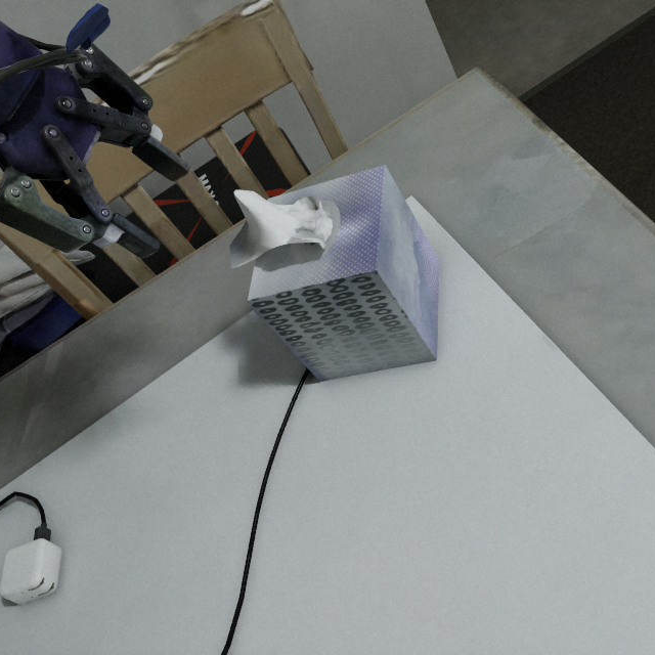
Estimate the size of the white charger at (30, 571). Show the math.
Actual span ≈ 5.5 cm
Opposite edges: (25, 602), (36, 539)
Span in pixels = √((36 - 25)² + (602 - 539)²) = 64 px
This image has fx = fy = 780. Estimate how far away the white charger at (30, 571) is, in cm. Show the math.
Distance = focal length · actual span / span in pixels = 780 · 5.5 / 64 = 67.0 cm
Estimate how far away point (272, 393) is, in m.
0.720
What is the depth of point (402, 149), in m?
0.851
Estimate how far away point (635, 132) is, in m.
1.764
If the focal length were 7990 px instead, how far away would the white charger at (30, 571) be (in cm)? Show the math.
Distance = focal length · actual span / span in pixels = 7990 · 5.5 / 64 = 686.6 cm
